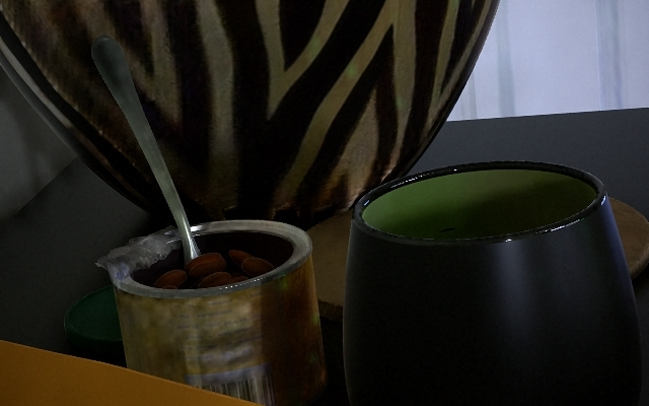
(1) is the spot at (251,350) closer than 300 mm to the camera
A) Yes
B) No
Solution: B) No
(2) Let me know whether the spoon located at (105,50) is farther from the camera than 1000 mm.
A) Yes
B) No
Solution: B) No
(3) Judging by depth only, is the spot at (311,140) nearer to the viewer than the spot at (53,154)?
A) Yes
B) No
Solution: A) Yes
(4) Could you estimate how far the spot at (140,285) is from the camera?
A) 678 mm
B) 1288 mm
C) 357 mm
Solution: A) 678 mm
